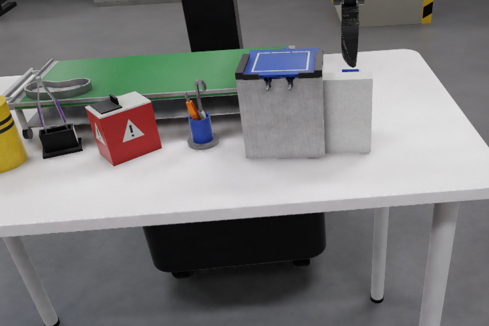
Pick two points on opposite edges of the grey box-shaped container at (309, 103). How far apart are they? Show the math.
Actual size ~ 20.9 cm
Edges: (239, 106), (372, 102)
Size in pixels = sqrt((372 - 239)**2 + (106 - 102)**2) = 133 px
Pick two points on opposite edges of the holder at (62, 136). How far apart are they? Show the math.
Actual size ~ 5.3 cm
Edges: (57, 126), (63, 154)
Size in pixels = sqrt((63 - 57)**2 + (154 - 126)**2) = 29 px
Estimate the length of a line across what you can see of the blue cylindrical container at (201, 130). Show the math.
Actual size ~ 5.1 cm
Edges: (199, 120), (205, 149)
Size in pixels = sqrt((205 - 199)**2 + (149 - 120)**2) = 30 px
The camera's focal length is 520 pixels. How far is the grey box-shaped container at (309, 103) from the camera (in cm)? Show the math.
Distance from the camera = focal length * actual size / size in pixels = 520 * 20.9 / 133 = 81.7 cm
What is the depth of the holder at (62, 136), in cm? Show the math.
Distance from the camera = focal length * actual size / size in pixels = 520 * 5.3 / 29 = 95.0 cm
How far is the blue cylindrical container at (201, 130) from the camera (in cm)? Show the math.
Distance from the camera = focal length * actual size / size in pixels = 520 * 5.1 / 30 = 88.4 cm
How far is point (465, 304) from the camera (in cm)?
166.1
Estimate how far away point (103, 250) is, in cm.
194.9
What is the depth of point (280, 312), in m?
1.665
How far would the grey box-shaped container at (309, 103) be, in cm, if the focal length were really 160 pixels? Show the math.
Distance from the camera = focal length * actual size / size in pixels = 160 * 20.9 / 133 = 25.1 cm
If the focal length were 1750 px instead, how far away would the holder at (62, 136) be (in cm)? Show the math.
Distance from the camera = focal length * actual size / size in pixels = 1750 * 5.3 / 29 = 319.8 cm
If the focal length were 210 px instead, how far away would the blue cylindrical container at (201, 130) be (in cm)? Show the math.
Distance from the camera = focal length * actual size / size in pixels = 210 * 5.1 / 30 = 35.7 cm
